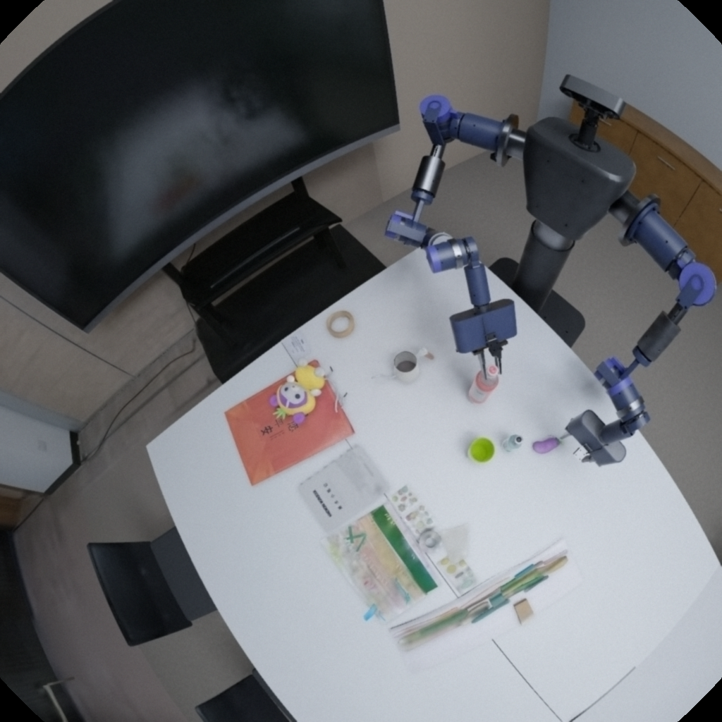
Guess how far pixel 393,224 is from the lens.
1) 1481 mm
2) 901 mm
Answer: 2
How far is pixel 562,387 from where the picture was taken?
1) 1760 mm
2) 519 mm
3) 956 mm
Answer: 3
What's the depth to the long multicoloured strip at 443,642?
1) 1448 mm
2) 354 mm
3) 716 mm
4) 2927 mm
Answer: 3
